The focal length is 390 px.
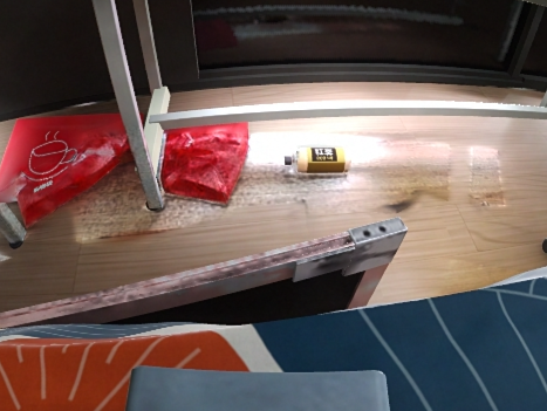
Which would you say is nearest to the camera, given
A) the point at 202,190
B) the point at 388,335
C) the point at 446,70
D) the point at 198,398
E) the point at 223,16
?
the point at 198,398

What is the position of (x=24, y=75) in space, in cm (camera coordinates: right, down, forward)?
(-107.2, -57.6, 140.6)

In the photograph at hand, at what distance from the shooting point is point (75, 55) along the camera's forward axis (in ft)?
4.596

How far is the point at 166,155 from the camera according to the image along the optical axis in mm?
1298

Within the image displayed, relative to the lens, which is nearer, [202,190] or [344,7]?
[202,190]

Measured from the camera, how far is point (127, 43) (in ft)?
4.638

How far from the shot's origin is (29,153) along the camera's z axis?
124.8 cm

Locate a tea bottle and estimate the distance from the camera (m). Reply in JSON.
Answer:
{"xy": [309, 155], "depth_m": 1.237}

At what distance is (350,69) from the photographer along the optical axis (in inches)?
66.00

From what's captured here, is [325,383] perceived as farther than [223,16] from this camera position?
No

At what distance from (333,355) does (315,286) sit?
0.180 m

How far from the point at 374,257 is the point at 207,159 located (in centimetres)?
101.4

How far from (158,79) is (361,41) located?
884 millimetres

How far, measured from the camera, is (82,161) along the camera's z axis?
1.209m

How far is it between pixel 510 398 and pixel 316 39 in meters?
1.651

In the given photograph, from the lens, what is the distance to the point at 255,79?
1634 millimetres

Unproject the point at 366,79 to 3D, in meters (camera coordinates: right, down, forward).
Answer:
(0.418, -0.575, 1.694)

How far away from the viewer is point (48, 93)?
4.928 ft

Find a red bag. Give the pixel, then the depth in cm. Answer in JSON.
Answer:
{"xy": [67, 164], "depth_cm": 119.6}
